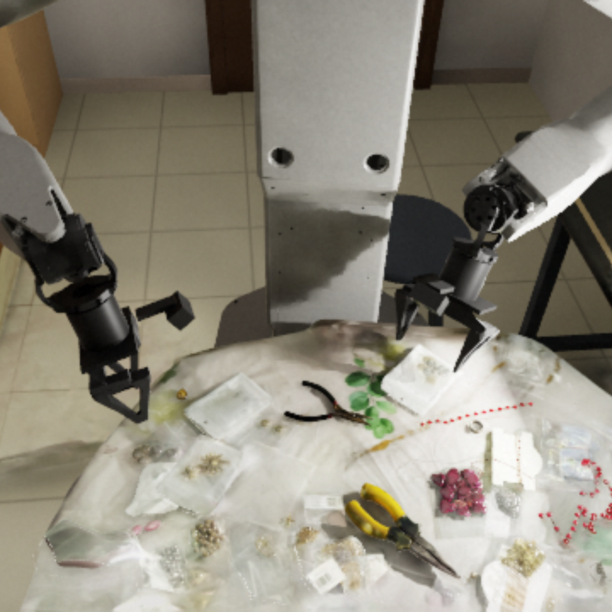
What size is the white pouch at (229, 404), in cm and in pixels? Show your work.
Actual size ≈ 10.4 cm
Edge pixels: (197, 426), (258, 385)
Apparent size = √((258 − 197)² + (426 − 385)²) = 73 px
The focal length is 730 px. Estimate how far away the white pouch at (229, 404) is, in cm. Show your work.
Depth = focal length × actual size / apparent size = 730 × 10.4 / 73 = 104.0 cm
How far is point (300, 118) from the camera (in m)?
0.870
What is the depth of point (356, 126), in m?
0.872
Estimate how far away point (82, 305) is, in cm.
78.5
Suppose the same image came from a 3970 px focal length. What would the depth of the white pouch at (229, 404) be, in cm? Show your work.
Depth = focal length × actual size / apparent size = 3970 × 10.4 / 73 = 565.6 cm
